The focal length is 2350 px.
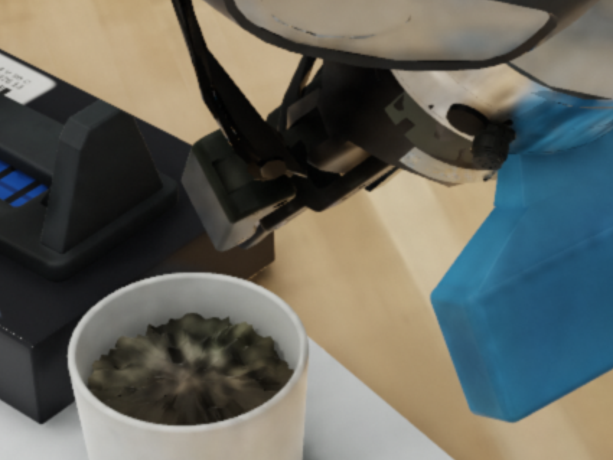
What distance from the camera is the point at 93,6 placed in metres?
1.10

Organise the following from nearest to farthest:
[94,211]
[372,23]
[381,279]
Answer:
[372,23], [94,211], [381,279]

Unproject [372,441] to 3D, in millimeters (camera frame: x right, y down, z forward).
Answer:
(24, 76, 843)

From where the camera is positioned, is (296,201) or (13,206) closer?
(296,201)

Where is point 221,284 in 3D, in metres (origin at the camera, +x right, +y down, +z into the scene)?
(-0.030, 0.019, 0.831)

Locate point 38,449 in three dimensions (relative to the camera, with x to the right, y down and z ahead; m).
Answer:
(-0.097, 0.079, 0.845)

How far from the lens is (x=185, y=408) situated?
2.617 ft

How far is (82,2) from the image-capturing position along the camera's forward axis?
1102mm

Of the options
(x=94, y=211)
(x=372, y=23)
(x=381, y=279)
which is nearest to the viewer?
(x=372, y=23)

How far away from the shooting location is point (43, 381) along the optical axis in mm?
845

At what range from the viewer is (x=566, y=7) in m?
0.51

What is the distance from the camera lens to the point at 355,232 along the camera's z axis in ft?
3.12

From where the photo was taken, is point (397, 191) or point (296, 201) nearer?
point (296, 201)

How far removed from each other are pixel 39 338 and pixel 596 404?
206 millimetres

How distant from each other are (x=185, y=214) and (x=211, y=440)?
144mm

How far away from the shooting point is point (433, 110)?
0.62m

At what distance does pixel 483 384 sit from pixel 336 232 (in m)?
0.34

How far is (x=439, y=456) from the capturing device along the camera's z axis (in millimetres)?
836

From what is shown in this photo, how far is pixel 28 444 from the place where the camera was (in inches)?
33.35

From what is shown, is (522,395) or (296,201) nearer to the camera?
(522,395)

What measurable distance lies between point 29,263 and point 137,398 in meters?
0.09

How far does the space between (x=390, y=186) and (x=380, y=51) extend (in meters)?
0.45

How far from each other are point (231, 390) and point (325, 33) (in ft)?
0.97
